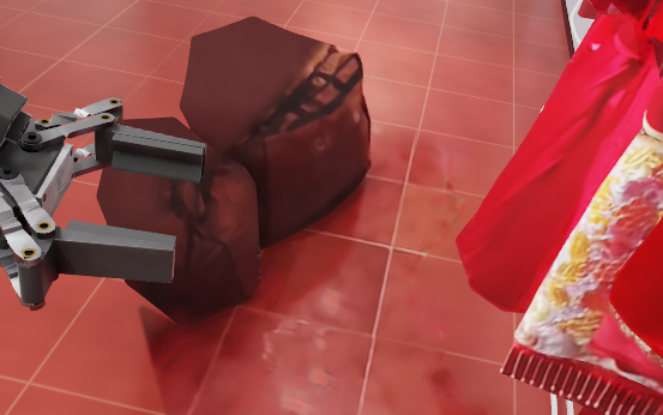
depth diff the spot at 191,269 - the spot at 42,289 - 1.417 m
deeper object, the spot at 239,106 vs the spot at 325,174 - the spot at 325,174
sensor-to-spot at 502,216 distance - 0.975 m
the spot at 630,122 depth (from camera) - 0.753 m
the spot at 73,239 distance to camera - 0.337 m
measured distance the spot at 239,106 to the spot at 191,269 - 0.504 m
